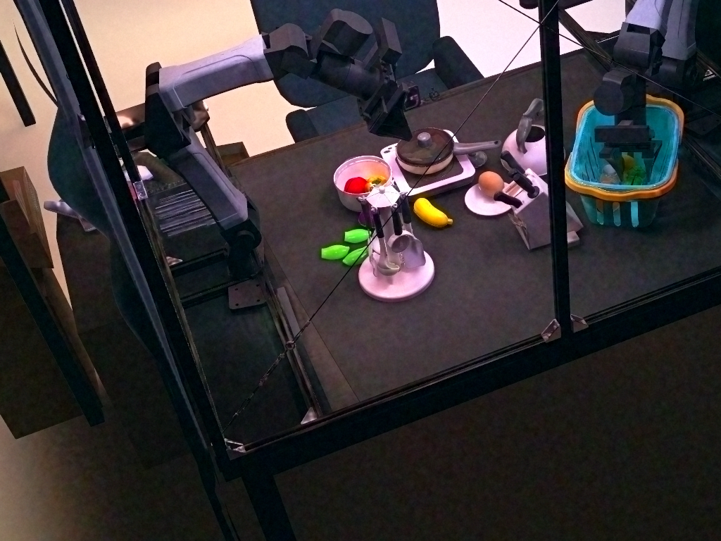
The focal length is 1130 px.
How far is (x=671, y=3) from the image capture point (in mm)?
2006

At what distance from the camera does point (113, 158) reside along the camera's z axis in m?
1.39

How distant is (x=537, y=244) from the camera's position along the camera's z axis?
2.06m

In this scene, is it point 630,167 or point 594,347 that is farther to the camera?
point 630,167

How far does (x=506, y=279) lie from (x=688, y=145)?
476 millimetres

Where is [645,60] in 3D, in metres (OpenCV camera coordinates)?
(0.498, -0.366, 1.977)

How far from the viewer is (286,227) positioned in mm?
2225

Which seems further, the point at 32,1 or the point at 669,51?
the point at 669,51

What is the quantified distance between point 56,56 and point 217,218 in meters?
0.57

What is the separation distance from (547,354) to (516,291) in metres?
0.15

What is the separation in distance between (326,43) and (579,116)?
57.8cm

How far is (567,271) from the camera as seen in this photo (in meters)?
1.79

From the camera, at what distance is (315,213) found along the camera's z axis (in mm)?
2240

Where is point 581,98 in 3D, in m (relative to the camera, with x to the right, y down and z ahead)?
(0.464, -0.359, 2.367)

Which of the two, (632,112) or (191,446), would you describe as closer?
(632,112)

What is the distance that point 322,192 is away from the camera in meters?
2.28

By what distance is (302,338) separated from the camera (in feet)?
6.59
